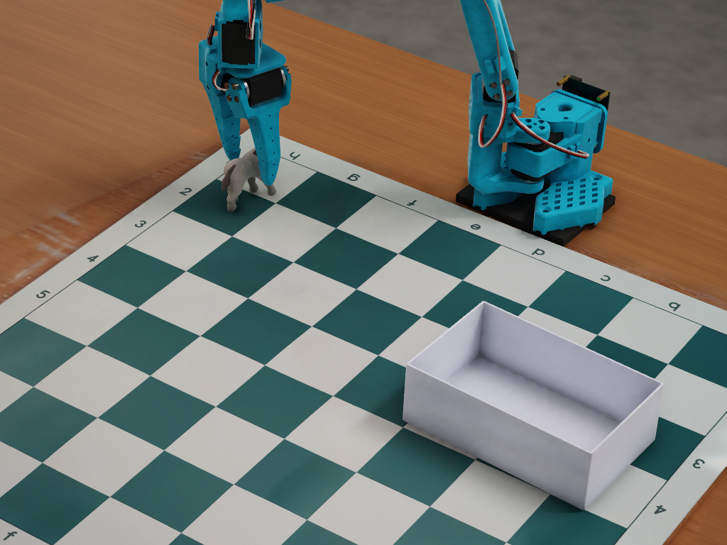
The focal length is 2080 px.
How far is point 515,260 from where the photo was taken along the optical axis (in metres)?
1.58

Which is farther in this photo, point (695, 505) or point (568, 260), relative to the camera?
point (568, 260)

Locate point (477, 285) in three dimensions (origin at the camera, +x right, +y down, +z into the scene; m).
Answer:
(0.085, 0.010, 1.548)

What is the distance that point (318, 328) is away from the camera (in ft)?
4.91

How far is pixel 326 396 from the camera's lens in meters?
1.43

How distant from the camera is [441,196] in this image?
1.65m

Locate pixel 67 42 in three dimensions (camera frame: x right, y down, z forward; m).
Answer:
(-0.260, -0.202, 1.825)

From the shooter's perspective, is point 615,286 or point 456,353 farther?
point 615,286

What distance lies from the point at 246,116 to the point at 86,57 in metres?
0.30

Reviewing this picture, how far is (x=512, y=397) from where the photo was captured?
4.717 ft

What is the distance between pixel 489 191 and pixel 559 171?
2.47 inches

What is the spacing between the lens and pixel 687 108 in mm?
3222

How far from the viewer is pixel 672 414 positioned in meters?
1.43

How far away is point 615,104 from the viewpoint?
322.2 cm

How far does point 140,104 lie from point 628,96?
161.9 cm

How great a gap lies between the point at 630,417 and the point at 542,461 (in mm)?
64

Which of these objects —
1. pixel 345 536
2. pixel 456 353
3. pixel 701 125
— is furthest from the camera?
pixel 701 125
